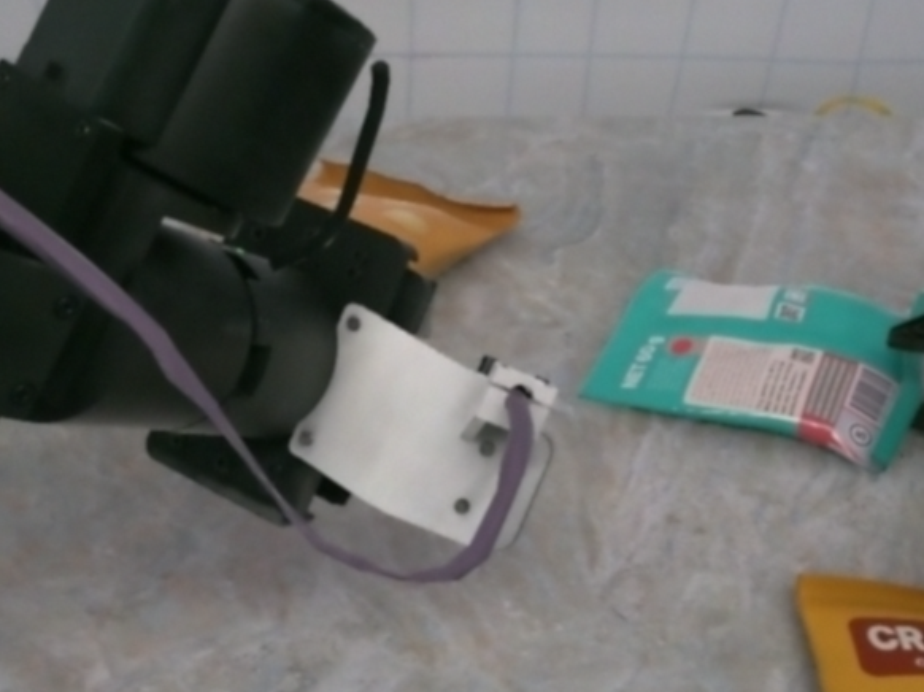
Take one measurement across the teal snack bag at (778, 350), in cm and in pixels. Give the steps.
Physical span ≈ 16.4 cm
Edges: (625, 311), (923, 387)
Span in the image = √((923 - 625)² + (387 - 311)²) = 308 px
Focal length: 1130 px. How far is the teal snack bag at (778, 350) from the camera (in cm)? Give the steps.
Depth = focal length × physical span / span in the image = 1130 × 16.4 / 308 = 60.2 cm
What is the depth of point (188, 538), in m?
0.490
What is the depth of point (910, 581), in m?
0.487
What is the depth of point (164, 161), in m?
0.266
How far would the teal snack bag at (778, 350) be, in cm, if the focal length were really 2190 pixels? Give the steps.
Depth = focal length × physical span / span in the image = 2190 × 16.4 / 308 = 116.6 cm
